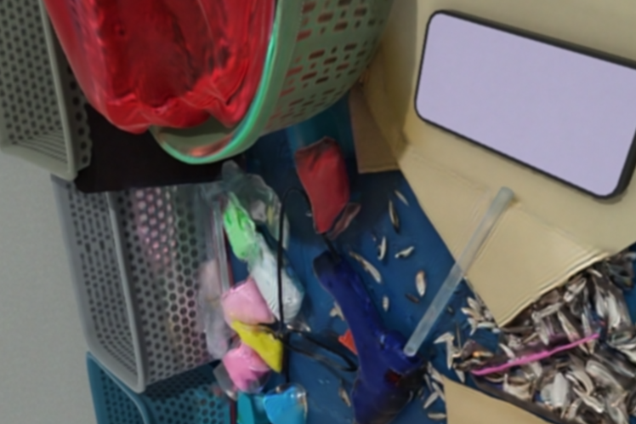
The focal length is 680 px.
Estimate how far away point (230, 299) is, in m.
0.664
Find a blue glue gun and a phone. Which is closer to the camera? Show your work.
Blue glue gun: pixel (376, 344), depth ≈ 50.3 cm
Phone: pixel (548, 119), depth ≈ 35.2 cm
Compare the depths: 35.2 < 50.3
Answer: phone
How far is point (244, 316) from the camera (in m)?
0.661
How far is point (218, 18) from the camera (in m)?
0.414
